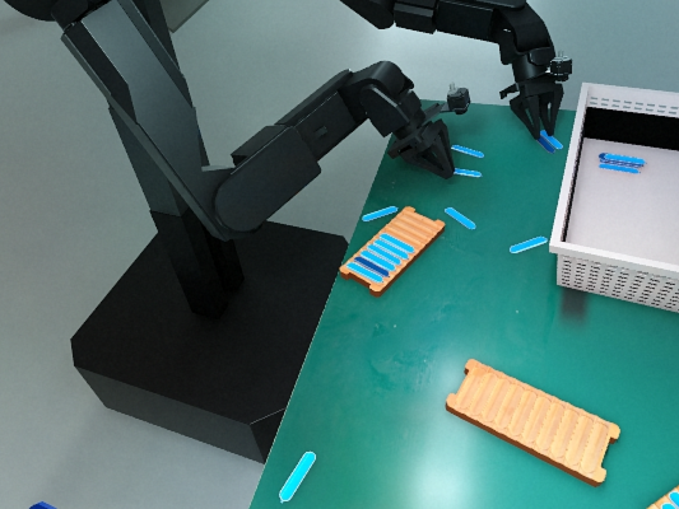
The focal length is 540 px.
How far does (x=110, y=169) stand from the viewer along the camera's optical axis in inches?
89.62

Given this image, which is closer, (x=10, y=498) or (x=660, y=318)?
(x=660, y=318)

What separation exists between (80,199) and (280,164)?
1.70 metres

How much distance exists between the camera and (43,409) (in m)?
1.50

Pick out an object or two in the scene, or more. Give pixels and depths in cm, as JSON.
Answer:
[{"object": "tan grooved board", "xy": [506, 398], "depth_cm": 64.5}]

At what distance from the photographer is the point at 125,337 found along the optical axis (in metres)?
1.34

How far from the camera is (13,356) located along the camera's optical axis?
162.9 cm

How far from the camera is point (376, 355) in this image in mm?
713

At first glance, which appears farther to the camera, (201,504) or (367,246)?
(201,504)

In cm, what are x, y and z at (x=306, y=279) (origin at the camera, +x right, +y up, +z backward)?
(-8.9, -6.6, -143.9)

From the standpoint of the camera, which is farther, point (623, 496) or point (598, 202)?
point (598, 202)

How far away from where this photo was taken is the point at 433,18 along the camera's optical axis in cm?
103.3

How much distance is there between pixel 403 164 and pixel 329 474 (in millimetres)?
574

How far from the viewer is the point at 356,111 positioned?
0.84 metres

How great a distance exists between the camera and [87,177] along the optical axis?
225.0 centimetres

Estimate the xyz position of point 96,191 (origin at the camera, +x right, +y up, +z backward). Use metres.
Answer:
(-0.994, 0.258, -2.178)

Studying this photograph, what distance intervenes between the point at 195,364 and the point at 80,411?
0.47 meters

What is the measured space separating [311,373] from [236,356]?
2.052 feet
